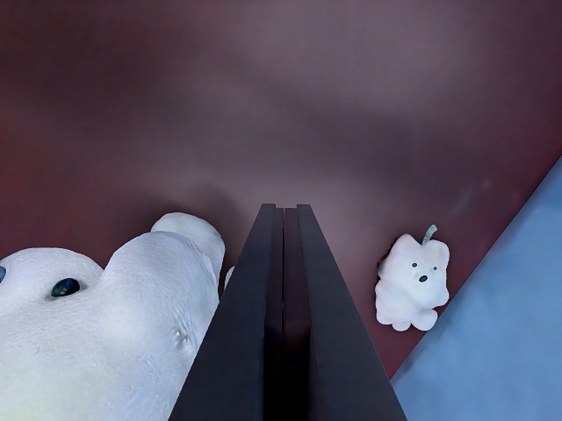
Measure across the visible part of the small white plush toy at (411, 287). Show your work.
True size: about 6.7 cm
Opposite edges: (411, 323), (413, 237)
Apparent size = sqrt((413 - 411)^2 + (323 - 237)^2) = 86 px
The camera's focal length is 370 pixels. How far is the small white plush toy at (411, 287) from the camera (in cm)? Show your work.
Distance = focal length * true size / apparent size = 370 * 6.7 / 86 = 28.8 cm
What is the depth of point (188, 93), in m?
0.289
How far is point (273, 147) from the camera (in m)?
0.294
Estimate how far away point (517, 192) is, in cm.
29.3
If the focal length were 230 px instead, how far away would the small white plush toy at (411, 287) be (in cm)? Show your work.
Distance = focal length * true size / apparent size = 230 * 6.7 / 86 = 17.9 cm
